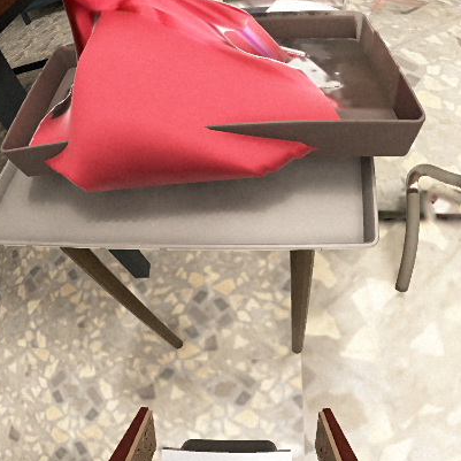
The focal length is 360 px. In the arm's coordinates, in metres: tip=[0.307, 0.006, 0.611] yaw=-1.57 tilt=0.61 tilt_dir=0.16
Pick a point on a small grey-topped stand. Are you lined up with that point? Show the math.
Small grey-topped stand: at (118, 291)
Where the gripper would land if lowered vertically: (274, 417)
Gap right in the picture ≈ -0.207 m
Gap up in the picture ≈ 0.174 m
Picture right, in the arm's axes = (cos(yaw), sin(yaw)) = (cos(-1.57), sin(-1.57)) = (0.001, -1.000)
Picture up, in the arm's axes = (-sin(yaw), cos(yaw)) = (1.000, 0.001)
Move = gap right × picture right + gap up × picture up = -0.207 × (0.001, -1.000) + 0.174 × (1.000, 0.001) = (0.174, 0.207) m
New position = tip + move = (0.307, 0.006) + (0.174, 0.207) = (0.481, 0.213) m
Distance to move = √(0.174² + 0.207²) = 0.270 m
Lined up (within 0.02 m)? 0.270 ≥ 0.02, so no
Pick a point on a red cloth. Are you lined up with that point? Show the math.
Red cloth: at (196, 58)
Where the gripper would land if lowered vertically: (274, 417)
Gap right in the picture ≈ -0.027 m
Gap up in the picture ≈ 0.237 m
Picture right, in the arm's axes = (cos(yaw), sin(yaw)) = (cos(-1.57), sin(-1.57)) = (0.001, -1.000)
Picture up, in the arm's axes = (-sin(yaw), cos(yaw)) = (1.000, 0.001)
Move = gap right × picture right + gap up × picture up = -0.027 × (0.001, -1.000) + 0.237 × (1.000, 0.001) = (0.237, 0.027) m
New position = tip + move = (0.307, 0.006) + (0.237, 0.027) = (0.544, 0.033) m
Distance to move = √(0.237² + 0.027²) = 0.239 m
Lined up (within 0.02 m)? 0.239 ≥ 0.02, so no
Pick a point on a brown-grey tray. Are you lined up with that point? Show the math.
Brown-grey tray: at (371, 102)
Where the gripper would land if lowered vertically: (274, 417)
Gap right in the picture ≈ 0.111 m
Gap up in the picture ≈ 0.236 m
Picture right, in the arm's axes = (cos(yaw), sin(yaw)) = (cos(-1.57), sin(-1.57)) = (0.001, -1.000)
Picture up, in the arm's axes = (-sin(yaw), cos(yaw)) = (1.000, 0.001)
Move = gap right × picture right + gap up × picture up = 0.111 × (0.001, -1.000) + 0.236 × (1.000, 0.001) = (0.236, -0.111) m
New position = tip + move = (0.307, 0.006) + (0.236, -0.111) = (0.543, -0.105) m
Distance to move = √(0.236² + (-0.111)²) = 0.261 m
Lined up (within 0.02 m)? 0.261 ≥ 0.02, so no
